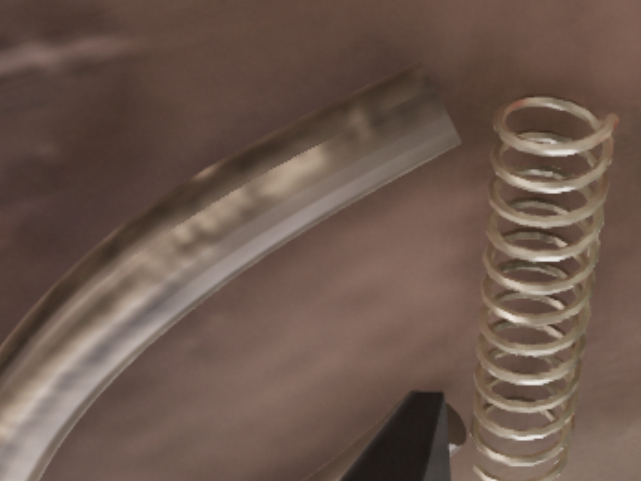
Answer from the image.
distance camera the point at [582, 290]
A) 6.0 centimeters
B) 12.5 centimeters
=> B
distance camera the point at [133, 321]
A) 24.4 centimeters
B) 11.7 centimeters
C) 50.6 centimeters
D) 105.2 centimeters
=> B
distance camera the pliers at [8, 441]
A) 27.3 centimeters
B) 12.5 centimeters
C) 5.7 centimeters
=> B
distance camera the point at [549, 234]
A) 7.6 centimeters
B) 12.9 centimeters
=> B
distance camera the coil spring at [571, 367]
A) 20.7 centimeters
B) 5.0 centimeters
C) 12.9 centimeters
D) 8.0 centimeters
=> C
distance camera the point at [290, 177]
A) 5.2 centimeters
B) 11.1 centimeters
=> B
